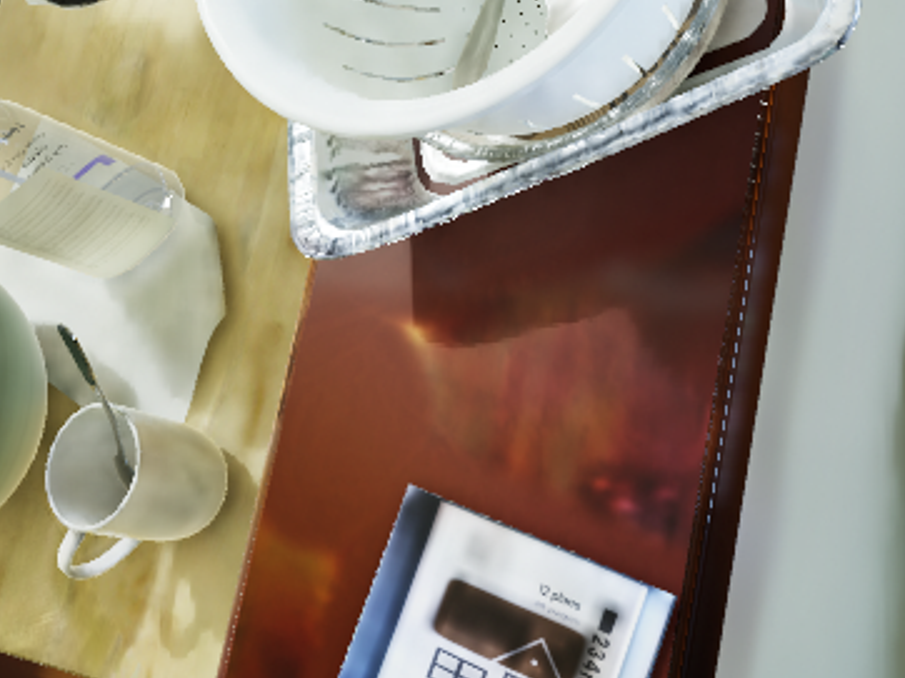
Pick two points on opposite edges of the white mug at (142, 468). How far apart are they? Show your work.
Physical size: about 11.2 cm
Edge pixels: (52, 508), (212, 439)
Size in the image = sqrt((212 - 52)^2 + (508 - 439)^2) = 174 px
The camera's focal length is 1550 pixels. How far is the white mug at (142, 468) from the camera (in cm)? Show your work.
Distance from the camera = focal length * physical size / size in the image = 1550 * 11.2 / 174 = 99.8 cm
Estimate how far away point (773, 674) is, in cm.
97.0
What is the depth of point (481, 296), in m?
0.819
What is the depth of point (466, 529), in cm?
77.9
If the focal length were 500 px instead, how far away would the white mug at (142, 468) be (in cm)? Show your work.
Distance from the camera = focal length * physical size / size in the image = 500 * 11.2 / 174 = 32.2 cm
